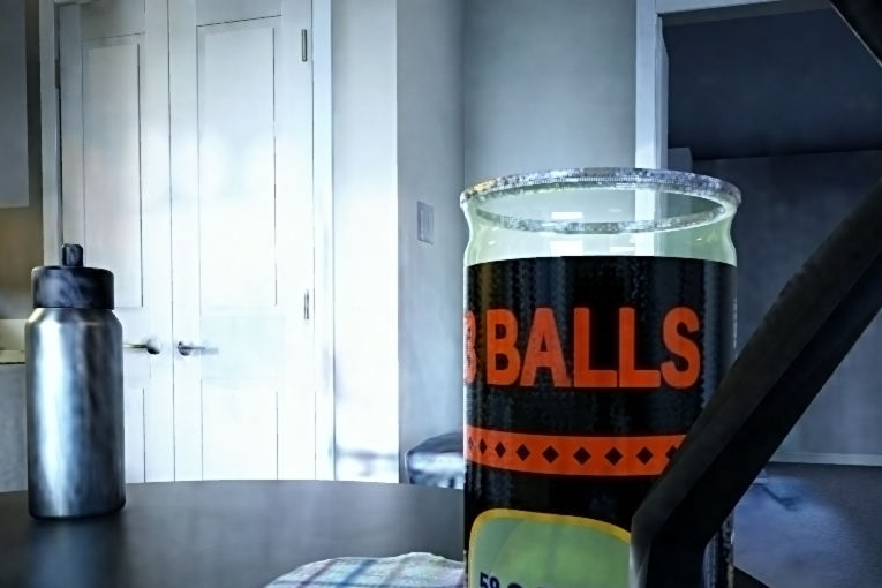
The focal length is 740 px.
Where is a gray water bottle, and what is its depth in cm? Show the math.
Location: (73, 452)
Opposite edges: (73, 308), (76, 519)
Size in the image = sqrt((76 - 73)^2 + (519 - 308)^2) = 211 px
Physical size ≈ 21.2 cm
Depth = focal length * physical size / size in the image = 740 * 21.2 / 211 = 74.4 cm
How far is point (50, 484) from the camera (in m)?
0.732
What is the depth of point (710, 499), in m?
0.032
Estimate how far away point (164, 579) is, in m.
0.557
